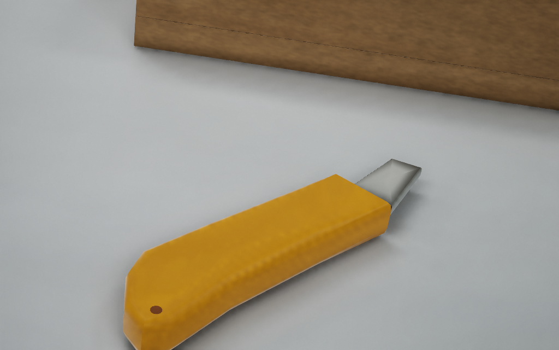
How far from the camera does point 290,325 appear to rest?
372mm

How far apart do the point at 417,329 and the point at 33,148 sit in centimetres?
17.2

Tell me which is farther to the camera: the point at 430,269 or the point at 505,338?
the point at 430,269

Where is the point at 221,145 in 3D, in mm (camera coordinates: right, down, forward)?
(-25, -13, 456)

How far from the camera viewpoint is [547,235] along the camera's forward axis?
0.433m

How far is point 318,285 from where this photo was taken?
0.391 m

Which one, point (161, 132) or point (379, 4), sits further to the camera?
point (379, 4)

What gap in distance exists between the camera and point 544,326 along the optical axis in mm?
389

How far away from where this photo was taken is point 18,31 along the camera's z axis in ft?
1.679

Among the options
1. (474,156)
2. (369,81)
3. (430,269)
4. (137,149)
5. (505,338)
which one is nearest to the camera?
(505,338)

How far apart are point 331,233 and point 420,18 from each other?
0.145 metres

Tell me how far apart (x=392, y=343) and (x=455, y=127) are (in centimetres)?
15.1

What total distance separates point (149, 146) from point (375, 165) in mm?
96

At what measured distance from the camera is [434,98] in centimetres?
51.2

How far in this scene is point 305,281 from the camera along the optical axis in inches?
15.41

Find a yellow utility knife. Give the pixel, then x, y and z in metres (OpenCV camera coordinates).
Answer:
(207, 258), at (-0.025, 0.028, 0.368)

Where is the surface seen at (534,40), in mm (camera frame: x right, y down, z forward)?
(117, -62, 496)

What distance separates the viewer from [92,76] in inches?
19.21
